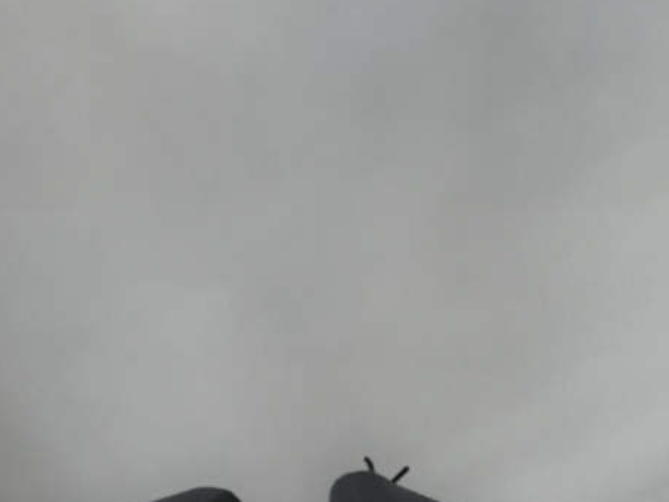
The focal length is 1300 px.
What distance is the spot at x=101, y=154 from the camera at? 12.4 centimetres
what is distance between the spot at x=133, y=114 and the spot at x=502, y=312 4.1 centimetres
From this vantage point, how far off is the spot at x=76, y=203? 12.5 centimetres
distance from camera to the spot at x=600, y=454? 13.5 centimetres
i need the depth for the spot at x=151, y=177 12.5 centimetres
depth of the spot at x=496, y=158 12.4 centimetres
